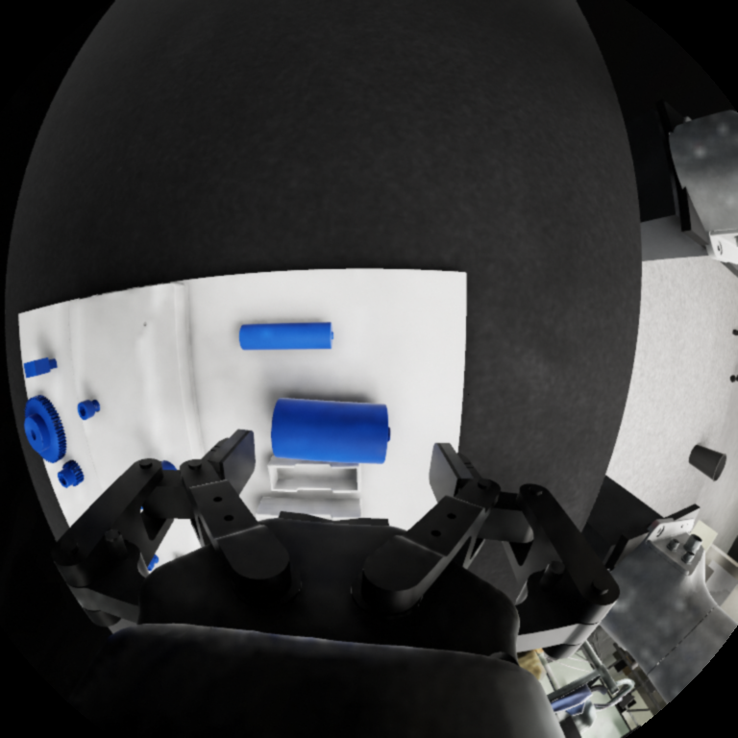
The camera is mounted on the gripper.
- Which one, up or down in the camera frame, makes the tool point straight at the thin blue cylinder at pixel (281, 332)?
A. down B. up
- B.
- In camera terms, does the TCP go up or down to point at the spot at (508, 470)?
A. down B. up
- A.
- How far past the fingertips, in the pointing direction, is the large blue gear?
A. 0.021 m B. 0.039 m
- A.
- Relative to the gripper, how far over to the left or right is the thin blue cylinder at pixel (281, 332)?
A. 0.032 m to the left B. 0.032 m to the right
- A.
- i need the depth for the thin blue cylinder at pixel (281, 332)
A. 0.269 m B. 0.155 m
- B.
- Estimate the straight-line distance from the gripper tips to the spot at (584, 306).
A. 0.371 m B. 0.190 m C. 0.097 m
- B.
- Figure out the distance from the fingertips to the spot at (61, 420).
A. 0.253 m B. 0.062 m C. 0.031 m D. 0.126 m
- A.
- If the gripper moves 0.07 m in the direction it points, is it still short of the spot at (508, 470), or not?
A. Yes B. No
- B.
